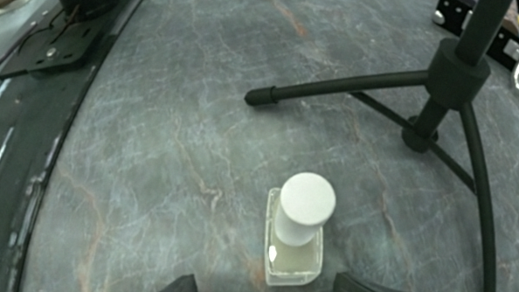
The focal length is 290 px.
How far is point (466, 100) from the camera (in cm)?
10.4
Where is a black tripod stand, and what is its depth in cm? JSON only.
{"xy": [453, 73], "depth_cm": 9.8}
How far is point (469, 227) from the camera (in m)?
0.134
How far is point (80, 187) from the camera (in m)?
0.156
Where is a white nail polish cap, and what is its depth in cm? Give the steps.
Position in the image: (305, 198)
Edge pixels: (278, 204), (330, 215)
Size in pixels = √((330 − 278)² + (215 − 204)²) = 53 px
True size ≈ 1.5 cm
Distance = focal length × true size / size in pixels = 290 × 1.5 / 53 = 8.2 cm
